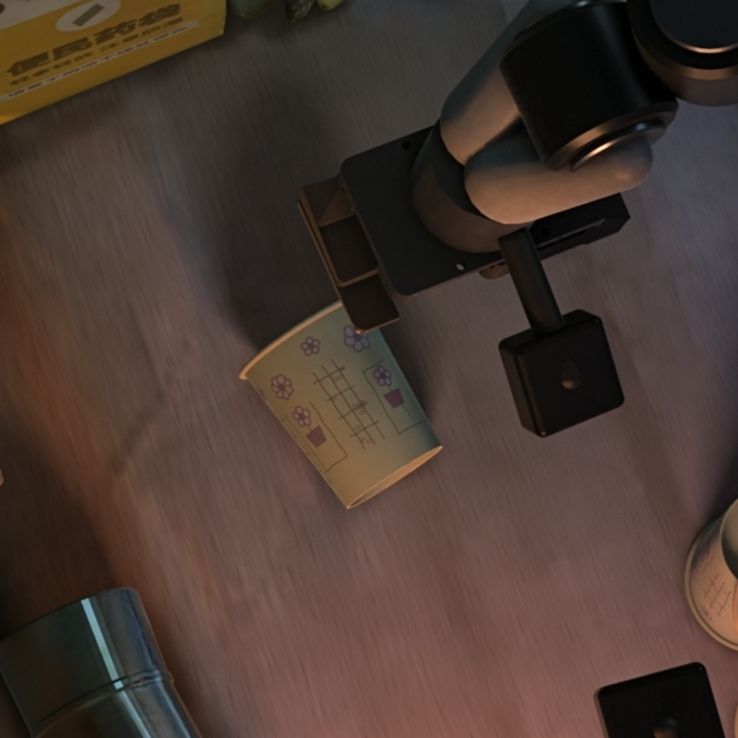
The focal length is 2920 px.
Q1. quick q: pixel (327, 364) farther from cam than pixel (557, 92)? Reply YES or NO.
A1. YES.

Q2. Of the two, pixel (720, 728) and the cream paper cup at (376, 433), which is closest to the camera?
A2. pixel (720, 728)

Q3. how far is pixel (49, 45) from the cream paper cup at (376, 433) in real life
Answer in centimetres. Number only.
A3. 24

